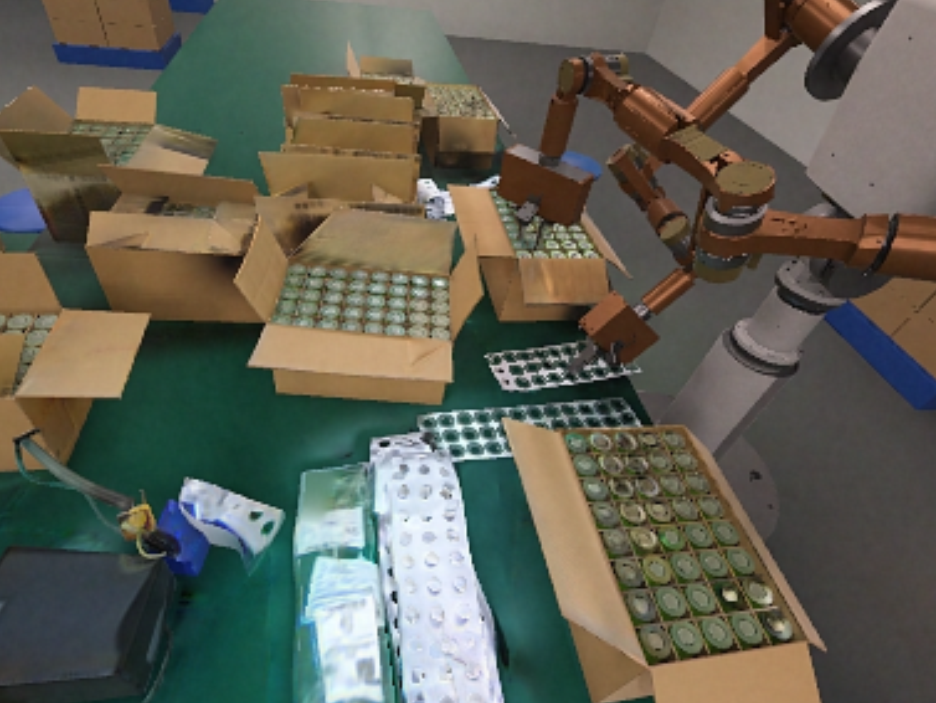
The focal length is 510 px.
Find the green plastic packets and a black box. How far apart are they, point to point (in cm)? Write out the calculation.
Green plastic packets: at (333, 637), depth ~ 60.3 cm
Black box: at (58, 629), depth ~ 52.2 cm
Difference in the image plane ~ 27.4 cm
Depth difference = 60.3 - 52.2 = 8.1 cm
Straight-line distance = sqrt(difference in the image plane**2 + depth difference**2) = sqrt(27.4**2 + 8.1**2) = 28.6 cm
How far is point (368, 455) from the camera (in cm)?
82.4
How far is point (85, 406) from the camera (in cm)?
81.8
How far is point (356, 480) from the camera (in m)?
0.761
